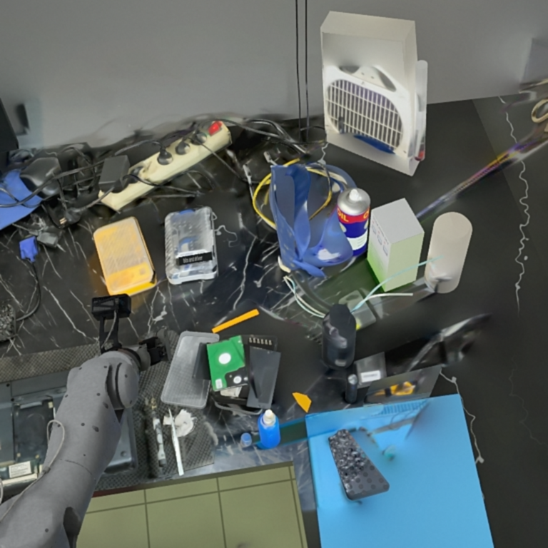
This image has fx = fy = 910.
The distance between the lens and the white fan at (362,70) is 5.9 ft.
The spot at (467,539) is at a depth of 5.2 ft.
The straight-line distance between the carton at (395,224) and the spray can at (347,204) is 0.4 ft.
The estimated depth of the spray can at (347,204) from the camera is 5.8 ft.
Seen from the camera, the carton at (395,224) lies at a depth of 5.7 ft.
The depth of the green hard drive at (222,362) is 5.7 ft.
The white fan at (362,70) lies at a distance from the dark bottle at (338,349) of about 1.8 ft.
